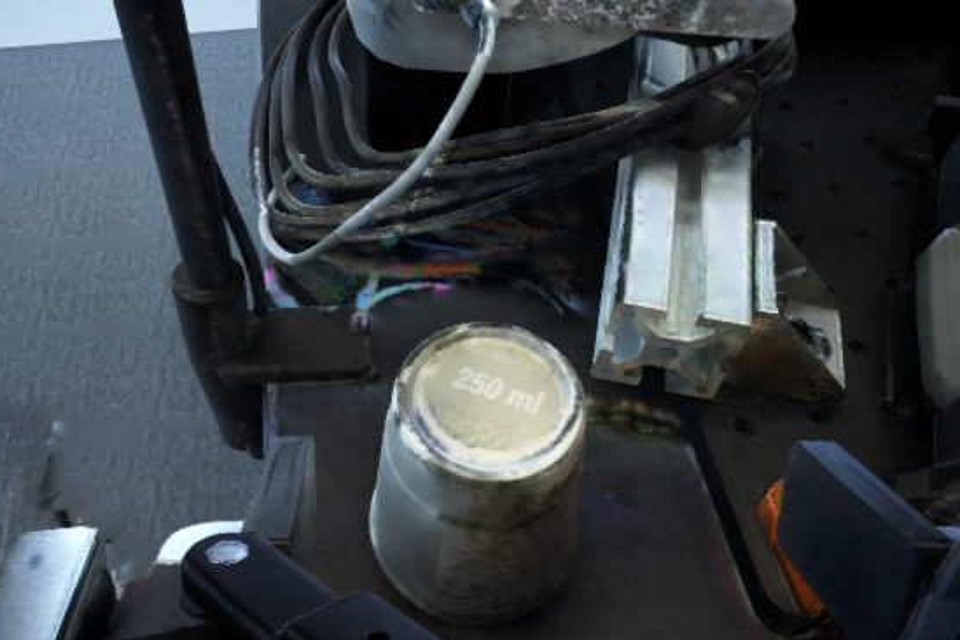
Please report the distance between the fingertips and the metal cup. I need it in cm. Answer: 4.7
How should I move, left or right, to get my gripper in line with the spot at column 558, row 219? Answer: right
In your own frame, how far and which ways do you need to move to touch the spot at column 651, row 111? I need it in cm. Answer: right by 5.6; up by 5.7; forward by 13.5
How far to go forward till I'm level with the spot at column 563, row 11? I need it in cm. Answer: 12.2
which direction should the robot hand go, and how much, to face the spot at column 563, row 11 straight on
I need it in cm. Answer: right by 2.4; up by 8.6
